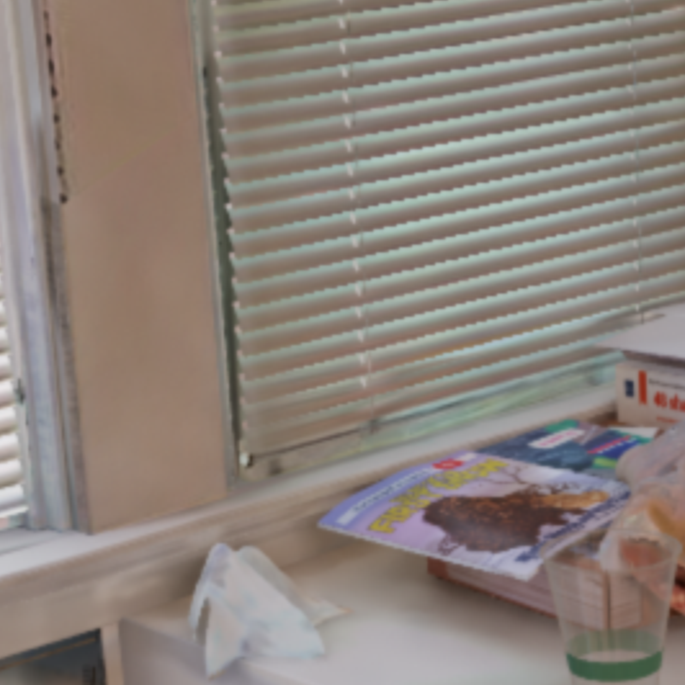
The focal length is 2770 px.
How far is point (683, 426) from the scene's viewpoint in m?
2.001

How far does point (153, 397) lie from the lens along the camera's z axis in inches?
81.30

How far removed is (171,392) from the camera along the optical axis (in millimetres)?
2075

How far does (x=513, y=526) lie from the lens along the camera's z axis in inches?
79.69

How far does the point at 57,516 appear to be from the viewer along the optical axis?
2.056 metres

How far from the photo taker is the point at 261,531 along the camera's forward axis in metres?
2.153

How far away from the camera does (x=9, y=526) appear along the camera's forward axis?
2066 millimetres

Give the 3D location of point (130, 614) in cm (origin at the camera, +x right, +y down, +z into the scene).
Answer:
(-15.9, 20.3, 207.9)

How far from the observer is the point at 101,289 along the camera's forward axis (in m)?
2.022

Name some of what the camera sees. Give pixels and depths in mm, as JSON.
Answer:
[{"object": "clear container", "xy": [619, 681], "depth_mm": 1779}, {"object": "lilac picture book", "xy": [508, 503], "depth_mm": 2068}]
